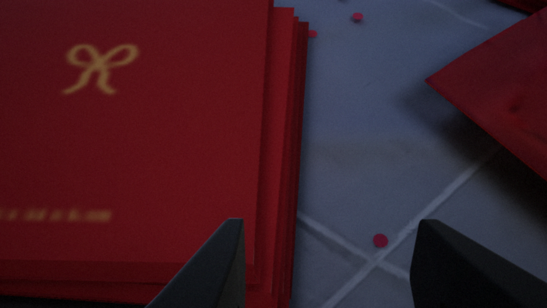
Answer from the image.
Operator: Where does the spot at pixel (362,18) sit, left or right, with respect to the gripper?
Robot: The lateral correction needed for the spot at pixel (362,18) is to the right.
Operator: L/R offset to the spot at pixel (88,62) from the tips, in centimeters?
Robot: To be in line with the spot at pixel (88,62), the fingertips should slide 8.5cm to the left.
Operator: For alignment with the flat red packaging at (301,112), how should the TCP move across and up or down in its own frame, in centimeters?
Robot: To center the flat red packaging at (301,112) on the tool axis, the gripper moves 0.2cm to the right and 3.1cm down.
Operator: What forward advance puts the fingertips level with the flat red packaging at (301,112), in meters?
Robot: The approach depth from the fingertips to the flat red packaging at (301,112) is about 0.122m.
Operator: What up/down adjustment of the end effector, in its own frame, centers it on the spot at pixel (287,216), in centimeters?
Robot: The up/down offset of the spot at pixel (287,216) from the tool axis, in gripper coordinates, is 4.6cm down.
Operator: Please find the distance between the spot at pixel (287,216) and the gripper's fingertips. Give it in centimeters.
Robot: Distance from the claw tips to the spot at pixel (287,216) is estimated at 8.2cm.
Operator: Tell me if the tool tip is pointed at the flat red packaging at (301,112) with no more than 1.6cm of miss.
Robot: nope
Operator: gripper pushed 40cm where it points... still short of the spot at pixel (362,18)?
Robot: nope
